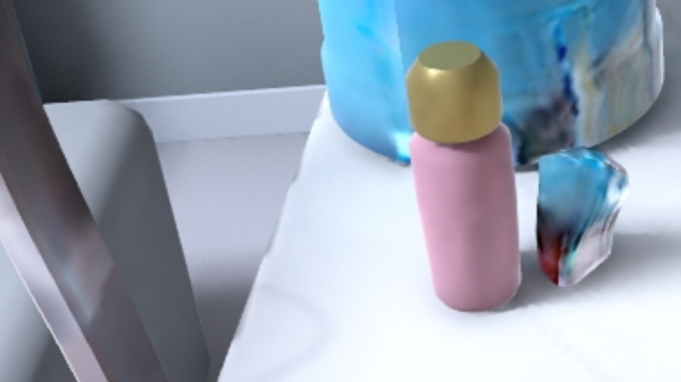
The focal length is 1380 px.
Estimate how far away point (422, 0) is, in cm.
58.5
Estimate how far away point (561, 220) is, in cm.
55.3
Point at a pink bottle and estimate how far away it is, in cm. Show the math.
Pixel: (463, 218)
Edges: (421, 224), (516, 214)
Span in the image = √((516 - 421)² + (224 - 214)²) = 96 px
Physical span ≈ 3.6 cm
Depth = focal length × physical span / span in the image = 1380 × 3.6 / 96 = 51.8 cm
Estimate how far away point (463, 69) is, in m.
0.49
